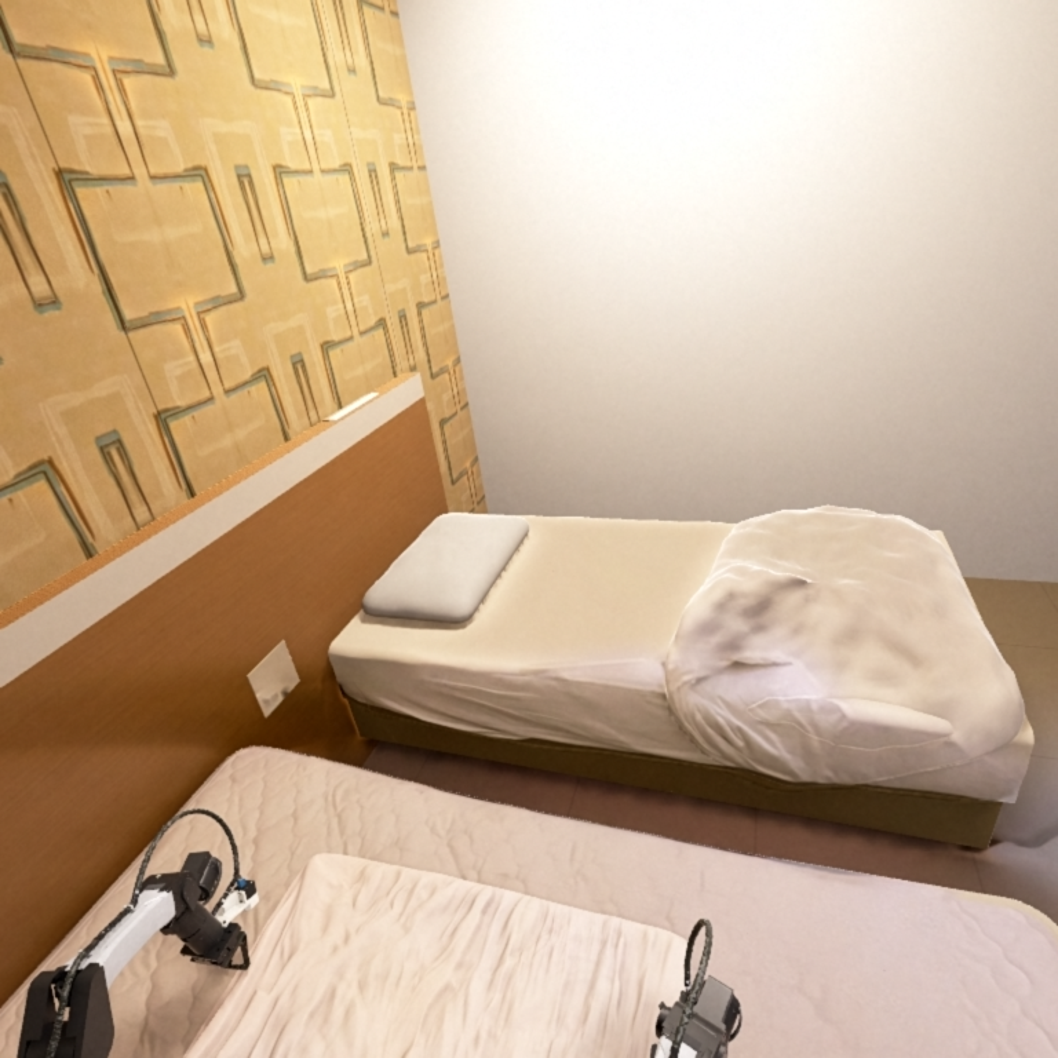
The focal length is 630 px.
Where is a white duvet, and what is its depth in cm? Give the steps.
Location: (779, 599)
Edges: (665, 679), (977, 614)
Apparent span = sqrt((977 - 665)^2 + (679 - 614)^2) = 319 px
True span ≈ 87.4 cm
Distance = focal length * true span / apparent span = 630 * 87.4 / 319 = 172.6 cm
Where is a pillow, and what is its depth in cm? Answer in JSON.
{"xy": [423, 579], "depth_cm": 223.7}
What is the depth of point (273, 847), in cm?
147.4
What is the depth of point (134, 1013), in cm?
119.6
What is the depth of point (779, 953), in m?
1.14
